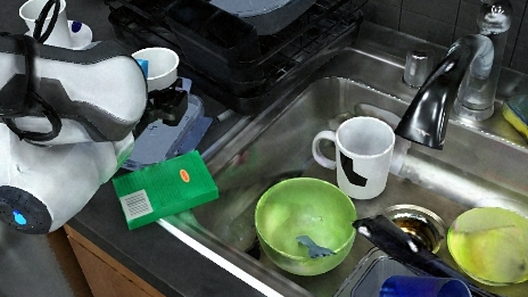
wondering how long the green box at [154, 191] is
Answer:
5.0 inches
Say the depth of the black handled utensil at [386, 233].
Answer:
32.5 inches
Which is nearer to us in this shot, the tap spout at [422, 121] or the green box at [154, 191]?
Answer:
the tap spout
